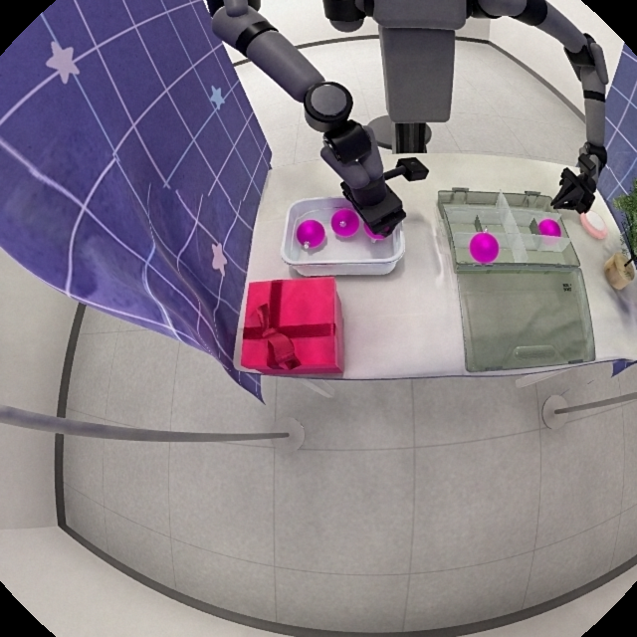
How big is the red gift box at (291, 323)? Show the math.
Actual span ~ 14.8 cm
Edge pixels: (243, 326), (337, 322)
Apparent span = sqrt((337 - 243)**2 + (326 - 322)**2) = 94 px
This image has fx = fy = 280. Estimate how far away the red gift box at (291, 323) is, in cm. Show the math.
Depth = focal length * actual span / apparent span = 280 * 14.8 / 94 = 44.1 cm
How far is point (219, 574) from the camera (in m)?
0.946
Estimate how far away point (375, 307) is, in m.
0.505
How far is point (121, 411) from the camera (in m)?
1.386
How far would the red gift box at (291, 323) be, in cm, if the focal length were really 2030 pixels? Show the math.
Depth = focal length * actual span / apparent span = 2030 * 14.8 / 94 = 319.6 cm
